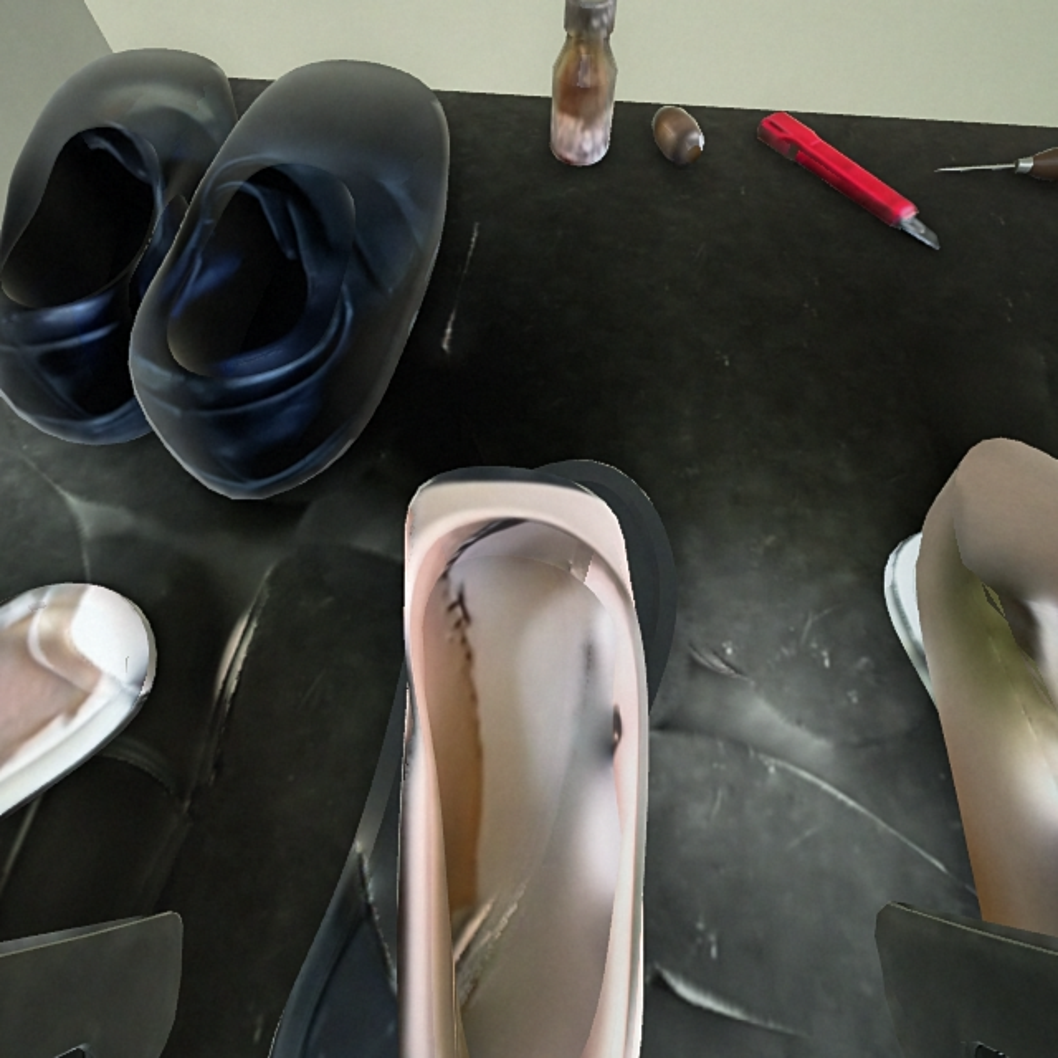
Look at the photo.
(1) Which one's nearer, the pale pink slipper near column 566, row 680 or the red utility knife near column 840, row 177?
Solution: pale pink slipper
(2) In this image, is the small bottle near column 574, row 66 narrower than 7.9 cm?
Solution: Yes
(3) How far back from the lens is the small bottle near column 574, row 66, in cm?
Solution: 30.2
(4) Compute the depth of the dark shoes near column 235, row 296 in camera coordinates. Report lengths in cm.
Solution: 25.9
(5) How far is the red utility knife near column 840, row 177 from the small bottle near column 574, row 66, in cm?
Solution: 16.9
